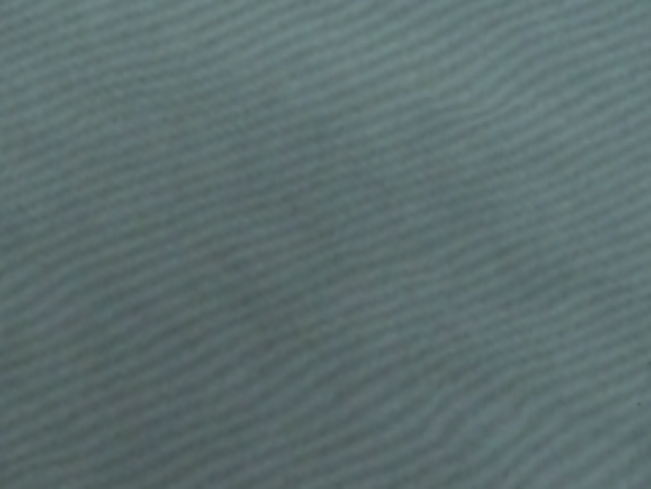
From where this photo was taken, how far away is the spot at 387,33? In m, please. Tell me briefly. The distance from the camera to the spot at 387,33 is 0.10 m.
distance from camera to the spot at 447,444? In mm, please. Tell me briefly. From the viewpoint of this photo, the spot at 447,444 is 88 mm away.
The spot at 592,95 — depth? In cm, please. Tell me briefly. The spot at 592,95 appears at a camera distance of 10 cm.
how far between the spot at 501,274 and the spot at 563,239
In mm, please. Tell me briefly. Measured point to point, the spot at 501,274 and the spot at 563,239 are 7 mm apart.
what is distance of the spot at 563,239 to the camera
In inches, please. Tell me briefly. The distance between the lens and the spot at 563,239 is 4 in.
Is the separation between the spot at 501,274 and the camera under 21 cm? yep
